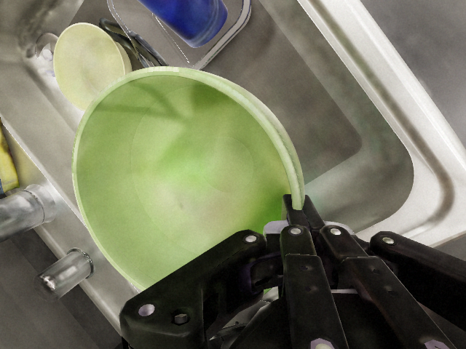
**on the wrist cam picture how far up or down is the black utensil at (144, 47) from where the fingers aim**
Up: 9.1 cm.

**Robot self-check: advance 10 cm in gripper direction; still short of the black utensil at (144, 47)? Answer yes or no.**
Yes.

**Should the TCP slide left or right to align with the black utensil at (144, 47)?**
Left.

